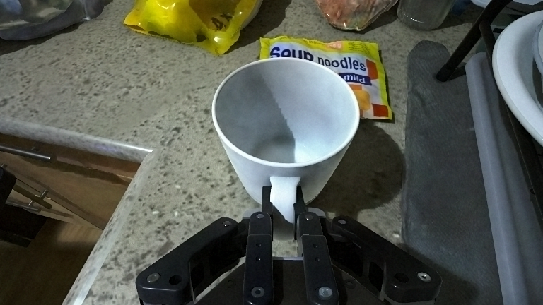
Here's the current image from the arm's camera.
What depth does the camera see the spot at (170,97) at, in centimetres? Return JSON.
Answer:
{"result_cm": 34.7}
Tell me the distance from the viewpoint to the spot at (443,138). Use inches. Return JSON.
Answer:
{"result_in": 11.9}
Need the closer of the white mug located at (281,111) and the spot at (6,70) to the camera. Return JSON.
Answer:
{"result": "white mug located at (281,111)"}
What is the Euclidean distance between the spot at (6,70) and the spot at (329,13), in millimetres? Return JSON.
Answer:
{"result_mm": 442}
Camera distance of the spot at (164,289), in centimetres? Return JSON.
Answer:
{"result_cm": 11.6}
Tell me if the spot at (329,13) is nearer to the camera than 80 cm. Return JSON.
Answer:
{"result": true}
